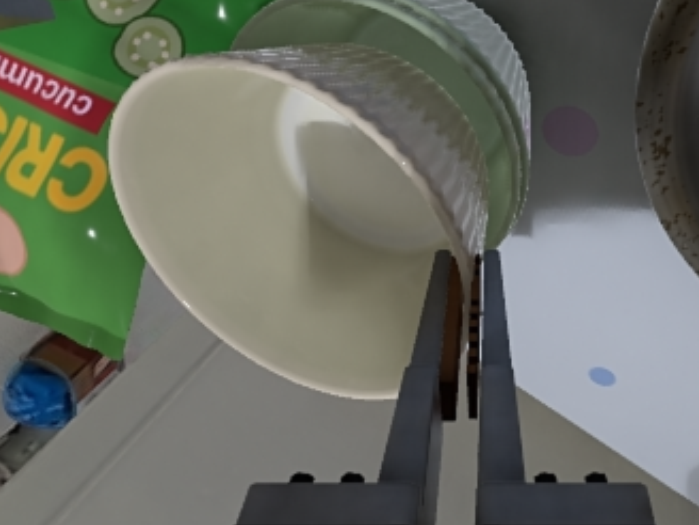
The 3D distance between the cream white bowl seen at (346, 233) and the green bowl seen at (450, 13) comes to nine centimetres.
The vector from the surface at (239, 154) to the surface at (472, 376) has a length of twelve centimetres.
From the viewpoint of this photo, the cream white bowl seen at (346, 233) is twenty-three centimetres away.
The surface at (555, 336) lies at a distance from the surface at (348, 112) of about twenty-three centimetres.
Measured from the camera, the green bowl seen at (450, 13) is seventeen centimetres away.
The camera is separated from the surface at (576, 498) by nine centimetres.
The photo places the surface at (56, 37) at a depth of twenty-four centimetres.
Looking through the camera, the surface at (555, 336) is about thirty-one centimetres away.
